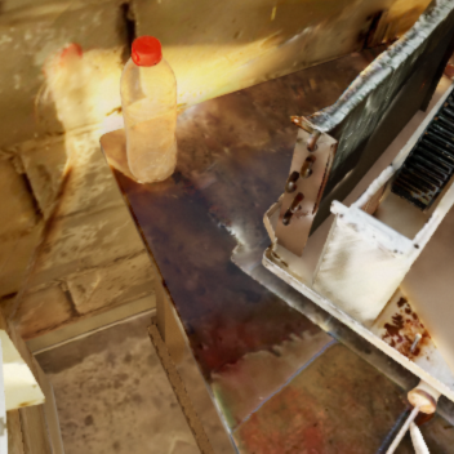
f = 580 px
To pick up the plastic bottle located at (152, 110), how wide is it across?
Approximately 2.4 inches

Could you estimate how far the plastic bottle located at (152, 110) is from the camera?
Approximately 25.5 inches

